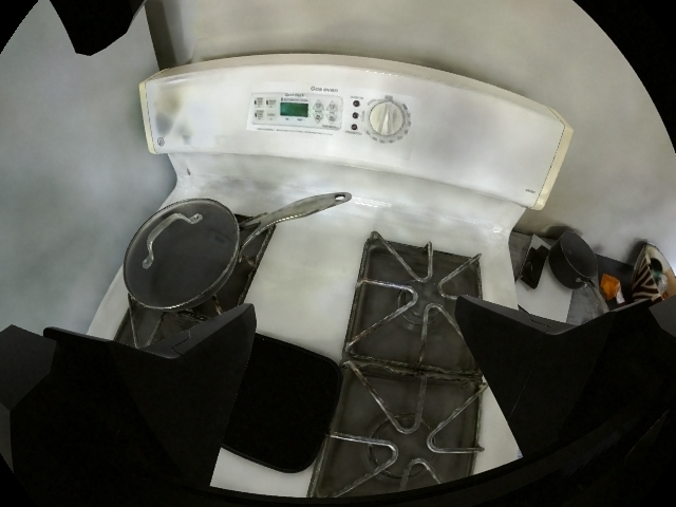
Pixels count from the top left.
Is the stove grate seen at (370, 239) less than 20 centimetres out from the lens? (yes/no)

No

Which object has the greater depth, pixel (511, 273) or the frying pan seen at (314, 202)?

Pixel (511, 273)

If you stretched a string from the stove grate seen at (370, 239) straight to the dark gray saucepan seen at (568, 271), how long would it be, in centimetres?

~59.9 centimetres

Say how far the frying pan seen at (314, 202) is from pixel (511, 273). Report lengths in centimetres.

~38.2 centimetres

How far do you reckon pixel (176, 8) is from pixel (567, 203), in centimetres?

~118.3 centimetres

